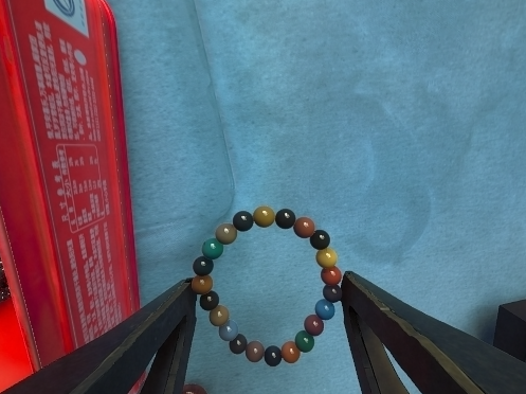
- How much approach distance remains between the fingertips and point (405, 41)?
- 0.079 metres
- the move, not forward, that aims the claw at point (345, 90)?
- 0.046 metres right, 0.076 metres up
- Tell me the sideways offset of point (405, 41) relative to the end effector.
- 0.078 metres right
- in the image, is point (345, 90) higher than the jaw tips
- Yes
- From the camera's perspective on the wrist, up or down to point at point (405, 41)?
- Up
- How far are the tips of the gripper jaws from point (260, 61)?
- 0.114 metres
